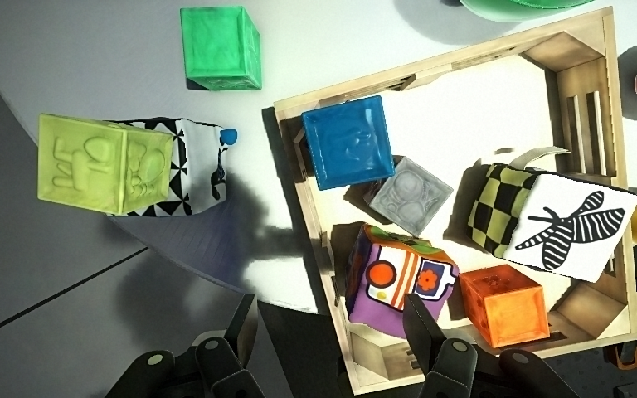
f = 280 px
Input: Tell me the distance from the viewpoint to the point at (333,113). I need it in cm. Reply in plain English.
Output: In this image, the depth of the point at (333,113) is roughly 18.4 centimeters.
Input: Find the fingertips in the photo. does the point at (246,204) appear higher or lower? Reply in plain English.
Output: In the photo, the point at (246,204) appears higher than the fingertips.
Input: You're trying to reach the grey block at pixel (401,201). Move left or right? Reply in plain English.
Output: Relative to the end effector, the grey block at pixel (401,201) falls on the right.
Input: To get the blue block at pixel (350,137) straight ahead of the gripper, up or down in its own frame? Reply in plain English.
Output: In the end effector's frame, pointing straight at the blue block at pixel (350,137) requires the gripper to move up.
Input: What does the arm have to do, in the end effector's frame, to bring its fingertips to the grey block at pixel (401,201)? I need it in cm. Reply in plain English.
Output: The TCP reaches the grey block at pixel (401,201) after a tool-frame translation of 6.8 centimeters right, 3.6 centimeters up and 9.5 centimeters forward.
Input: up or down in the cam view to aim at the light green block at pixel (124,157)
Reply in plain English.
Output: In the camera picture, the vertical way to aim at the light green block at pixel (124,157) is up.
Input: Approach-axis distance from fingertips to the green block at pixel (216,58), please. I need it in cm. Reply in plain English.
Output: In the gripper's forward direction, the gap from the tips to the green block at pixel (216,58) measures 10.8 centimeters.
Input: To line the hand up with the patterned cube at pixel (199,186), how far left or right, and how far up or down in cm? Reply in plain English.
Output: Depth aside, aligning with the patterned cube at pixel (199,186) needs a move of 10.9 centimeters left and 5.1 centimeters up.
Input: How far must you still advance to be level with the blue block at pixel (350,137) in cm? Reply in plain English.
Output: Only counting the approach direction, the blue block at pixel (350,137) is forward of the fingertip plane by 4.6 centimeters.
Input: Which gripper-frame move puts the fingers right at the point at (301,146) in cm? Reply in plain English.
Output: The displacement from the fingertips to the point at (301,146) in the end-effector frame is 2.4 centimeters left, 8.4 centimeters up and 15.1 centimeters forward.
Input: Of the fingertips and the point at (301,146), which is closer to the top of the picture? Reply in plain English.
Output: The point at (301,146) is closer to the top edge than the fingertips.
